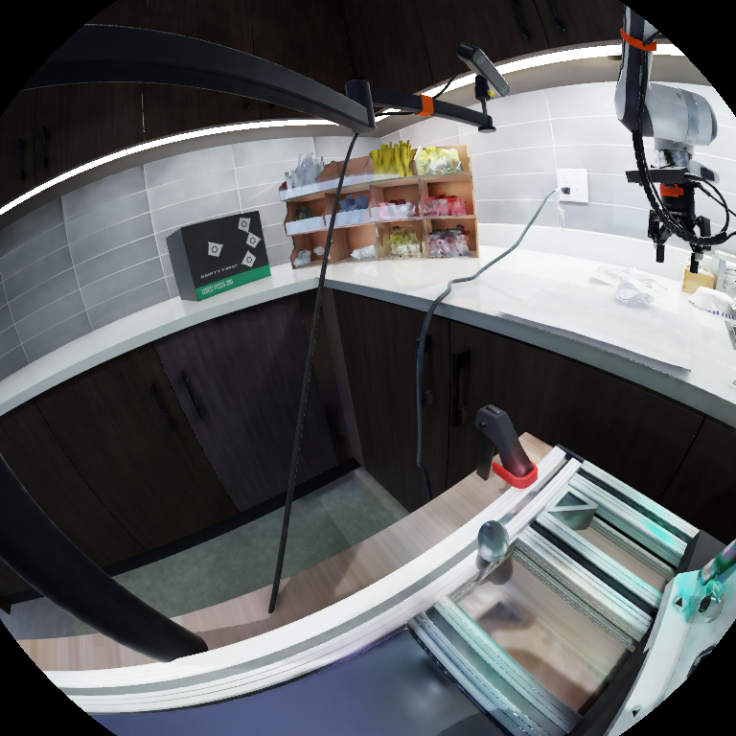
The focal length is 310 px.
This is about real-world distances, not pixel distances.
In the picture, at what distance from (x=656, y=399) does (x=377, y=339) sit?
60.0 centimetres

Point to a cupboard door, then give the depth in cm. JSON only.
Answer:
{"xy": [143, 420], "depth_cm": 73.3}

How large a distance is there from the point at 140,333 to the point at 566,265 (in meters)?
1.192

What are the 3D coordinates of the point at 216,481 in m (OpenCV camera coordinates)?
(-0.530, 0.396, 0.932)

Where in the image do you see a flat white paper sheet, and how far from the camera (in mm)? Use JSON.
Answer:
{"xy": [668, 350], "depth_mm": 249}

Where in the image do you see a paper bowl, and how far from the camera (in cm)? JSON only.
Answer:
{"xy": [705, 302], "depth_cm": 34.8}

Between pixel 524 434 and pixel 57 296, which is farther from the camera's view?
pixel 57 296

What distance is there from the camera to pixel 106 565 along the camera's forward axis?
751 mm

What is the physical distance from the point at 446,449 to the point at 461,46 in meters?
0.780

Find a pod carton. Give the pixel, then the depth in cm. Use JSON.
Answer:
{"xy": [193, 247], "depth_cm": 81.3}

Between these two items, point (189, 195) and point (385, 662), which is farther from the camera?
point (189, 195)

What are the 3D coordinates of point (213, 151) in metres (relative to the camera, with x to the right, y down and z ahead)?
(-0.679, -0.948, 0.993)

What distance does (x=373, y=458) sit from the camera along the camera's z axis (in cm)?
106.2

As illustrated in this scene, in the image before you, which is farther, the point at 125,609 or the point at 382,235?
the point at 382,235

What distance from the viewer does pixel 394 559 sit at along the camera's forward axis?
221mm

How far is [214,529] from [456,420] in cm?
106.7

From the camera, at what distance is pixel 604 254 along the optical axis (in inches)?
29.73

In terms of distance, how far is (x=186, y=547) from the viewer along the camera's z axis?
0.957m

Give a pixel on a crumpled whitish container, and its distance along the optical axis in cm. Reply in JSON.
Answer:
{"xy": [632, 292], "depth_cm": 41.0}

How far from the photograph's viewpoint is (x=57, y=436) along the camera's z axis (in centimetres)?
56.4

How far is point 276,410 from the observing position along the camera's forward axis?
3.234ft

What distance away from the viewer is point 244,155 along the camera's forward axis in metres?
1.077
